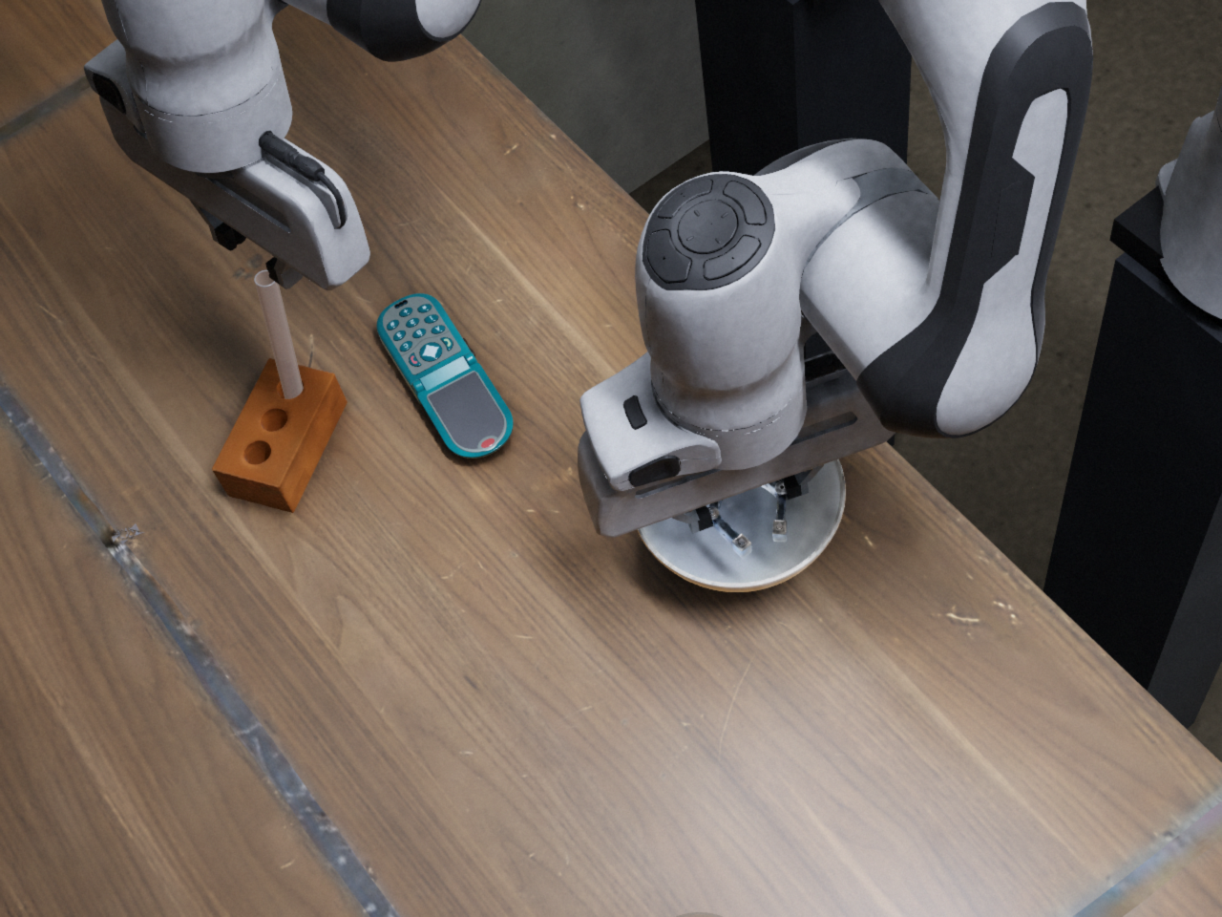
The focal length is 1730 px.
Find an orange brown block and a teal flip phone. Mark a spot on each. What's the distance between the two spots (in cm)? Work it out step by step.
Orange brown block: pixel (291, 447), depth ≈ 122.3 cm
Teal flip phone: pixel (456, 401), depth ≈ 125.2 cm
Offset across the image ≈ 11.9 cm
Depth offset = 125.2 - 122.3 = 2.9 cm
Straight-line distance = √(offset across the image² + depth offset²) = √(11.9² + 2.9²) = 12.2 cm
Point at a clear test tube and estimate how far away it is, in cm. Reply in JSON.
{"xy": [282, 351], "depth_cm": 121.0}
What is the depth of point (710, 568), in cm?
115.9
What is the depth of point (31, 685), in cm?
119.5
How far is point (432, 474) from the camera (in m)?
1.245
